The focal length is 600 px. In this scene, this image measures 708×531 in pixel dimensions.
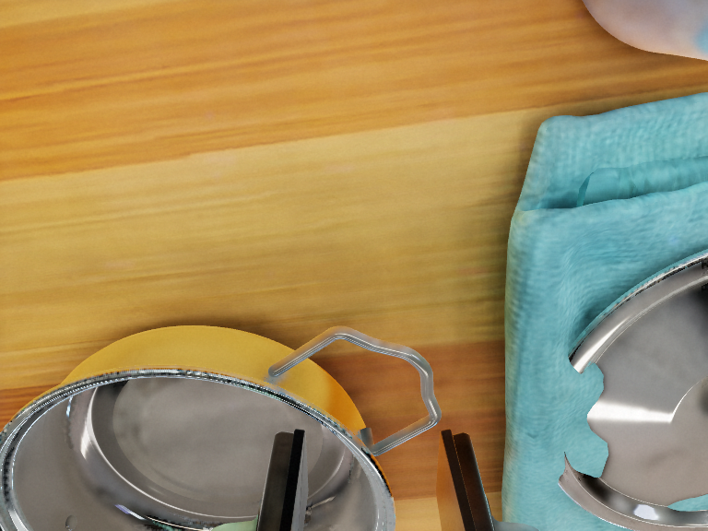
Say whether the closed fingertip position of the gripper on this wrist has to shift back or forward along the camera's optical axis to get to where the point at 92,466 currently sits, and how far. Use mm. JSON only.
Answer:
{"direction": "forward", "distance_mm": 24}

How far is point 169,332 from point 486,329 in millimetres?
79

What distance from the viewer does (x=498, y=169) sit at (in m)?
0.13

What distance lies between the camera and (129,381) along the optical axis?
0.16 metres

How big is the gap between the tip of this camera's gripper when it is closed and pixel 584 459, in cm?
5.7

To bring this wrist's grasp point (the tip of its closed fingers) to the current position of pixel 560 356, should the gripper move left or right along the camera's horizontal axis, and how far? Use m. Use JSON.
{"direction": "right", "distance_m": 0.043}

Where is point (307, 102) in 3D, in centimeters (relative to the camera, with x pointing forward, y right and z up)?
(12.6, -1.0, 3.4)

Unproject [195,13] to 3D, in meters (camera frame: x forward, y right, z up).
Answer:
(0.117, -0.031, 0.049)

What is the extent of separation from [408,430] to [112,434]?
0.295 ft

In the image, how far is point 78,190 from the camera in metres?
0.14

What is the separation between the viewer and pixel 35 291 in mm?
151

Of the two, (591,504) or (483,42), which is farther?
(591,504)

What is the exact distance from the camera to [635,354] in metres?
0.14

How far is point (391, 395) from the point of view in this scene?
0.548ft

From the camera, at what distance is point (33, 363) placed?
162 millimetres

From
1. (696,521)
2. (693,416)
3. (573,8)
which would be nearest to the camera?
(573,8)

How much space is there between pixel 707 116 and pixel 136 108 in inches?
4.64

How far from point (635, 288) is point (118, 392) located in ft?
0.44

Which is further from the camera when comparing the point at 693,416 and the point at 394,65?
the point at 693,416

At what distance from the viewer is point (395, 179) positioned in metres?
0.13

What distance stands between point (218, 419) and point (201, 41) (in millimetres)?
102

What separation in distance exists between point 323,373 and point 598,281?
0.07m

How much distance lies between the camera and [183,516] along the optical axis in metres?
0.19

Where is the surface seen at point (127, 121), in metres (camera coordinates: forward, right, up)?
(0.128, -0.049, 0.031)

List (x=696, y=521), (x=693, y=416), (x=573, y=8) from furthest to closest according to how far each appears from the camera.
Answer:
1. (x=696, y=521)
2. (x=693, y=416)
3. (x=573, y=8)

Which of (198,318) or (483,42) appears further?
(198,318)

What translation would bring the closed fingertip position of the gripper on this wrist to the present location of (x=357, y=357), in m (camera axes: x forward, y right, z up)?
(0.008, -0.004, 0.024)
